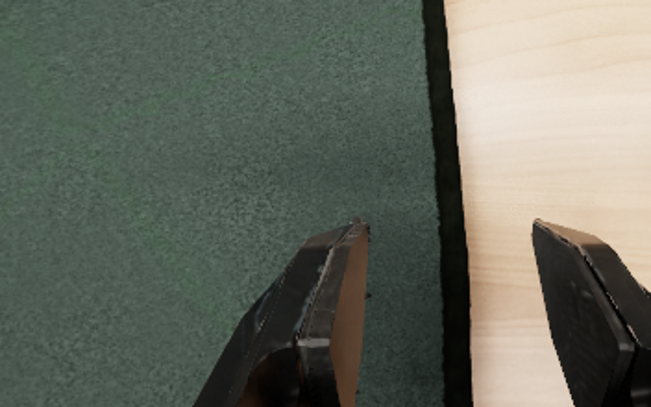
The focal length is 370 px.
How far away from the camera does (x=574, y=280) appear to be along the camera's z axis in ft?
0.200

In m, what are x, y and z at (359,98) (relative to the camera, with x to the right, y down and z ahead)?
(0.018, -0.044, 0.156)

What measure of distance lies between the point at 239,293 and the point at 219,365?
0.089m

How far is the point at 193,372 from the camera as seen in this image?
152mm

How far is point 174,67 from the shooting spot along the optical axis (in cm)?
18.2

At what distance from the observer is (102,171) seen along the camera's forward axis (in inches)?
7.09

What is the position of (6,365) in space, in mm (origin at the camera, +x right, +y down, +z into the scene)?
(-107, 58, 172)

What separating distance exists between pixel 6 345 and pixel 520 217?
0.652 feet

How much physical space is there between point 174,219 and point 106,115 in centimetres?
5.6

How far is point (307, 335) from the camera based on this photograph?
2.29 inches

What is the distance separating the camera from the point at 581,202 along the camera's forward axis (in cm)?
12.7

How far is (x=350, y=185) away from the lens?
149 mm

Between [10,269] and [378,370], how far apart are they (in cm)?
14.6

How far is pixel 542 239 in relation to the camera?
0.081 m

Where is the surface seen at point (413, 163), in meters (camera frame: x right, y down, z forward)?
(0.038, -0.016, 0.141)

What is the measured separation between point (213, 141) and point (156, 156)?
23 millimetres

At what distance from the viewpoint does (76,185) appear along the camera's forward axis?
18.2 cm

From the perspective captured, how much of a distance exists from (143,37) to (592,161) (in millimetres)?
201
